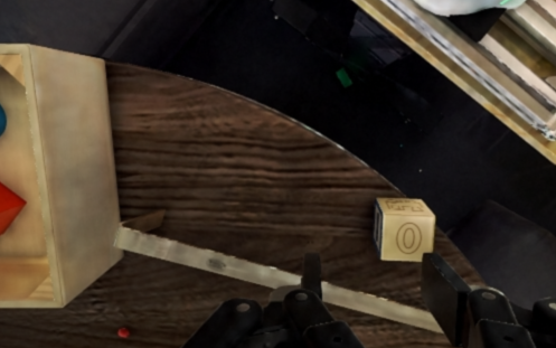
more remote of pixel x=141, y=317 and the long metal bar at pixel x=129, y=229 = pixel x=141, y=317
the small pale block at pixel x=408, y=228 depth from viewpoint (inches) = 8
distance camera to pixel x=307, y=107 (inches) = 48
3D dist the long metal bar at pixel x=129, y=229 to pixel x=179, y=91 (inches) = 4
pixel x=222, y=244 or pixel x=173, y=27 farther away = pixel x=173, y=27
